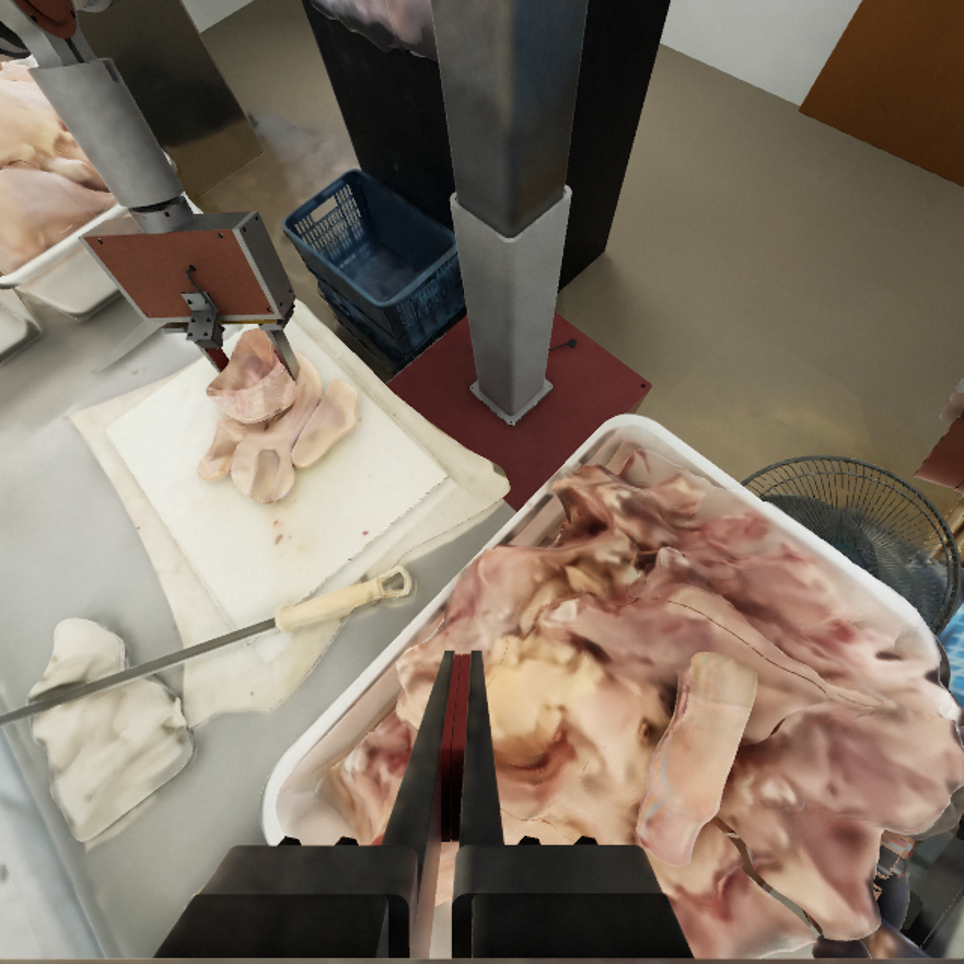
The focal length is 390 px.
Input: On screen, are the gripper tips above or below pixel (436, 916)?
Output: The gripper tips appear above pixel (436, 916) in the image.
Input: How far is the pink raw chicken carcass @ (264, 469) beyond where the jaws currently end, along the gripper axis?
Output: Roughly 33.1 cm ahead of the tips.
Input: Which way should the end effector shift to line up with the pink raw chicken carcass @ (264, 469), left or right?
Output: Going by the photo, left.
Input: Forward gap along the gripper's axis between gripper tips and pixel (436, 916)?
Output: Something like 13.4 cm.
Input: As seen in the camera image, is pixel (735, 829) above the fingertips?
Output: No.
